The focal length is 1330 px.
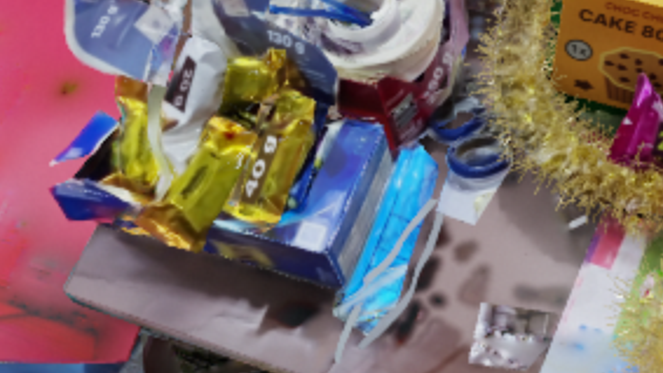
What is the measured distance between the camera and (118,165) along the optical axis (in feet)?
2.941

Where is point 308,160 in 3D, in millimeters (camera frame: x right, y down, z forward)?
(-14, -16, 842)

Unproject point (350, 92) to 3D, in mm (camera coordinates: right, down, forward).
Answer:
(12, -61, 863)

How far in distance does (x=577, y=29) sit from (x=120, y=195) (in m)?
0.318

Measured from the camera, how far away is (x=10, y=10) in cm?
131.8

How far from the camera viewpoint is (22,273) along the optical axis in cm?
119.3

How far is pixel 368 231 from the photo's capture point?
0.883m

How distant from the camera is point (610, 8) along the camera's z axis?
0.769 m

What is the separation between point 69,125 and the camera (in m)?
1.240

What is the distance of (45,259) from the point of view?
119.6 cm

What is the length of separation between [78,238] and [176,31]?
1.196 feet

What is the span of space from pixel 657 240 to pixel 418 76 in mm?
193

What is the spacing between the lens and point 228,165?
84.1cm

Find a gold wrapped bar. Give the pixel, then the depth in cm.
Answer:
[195, 214], 84.3 cm
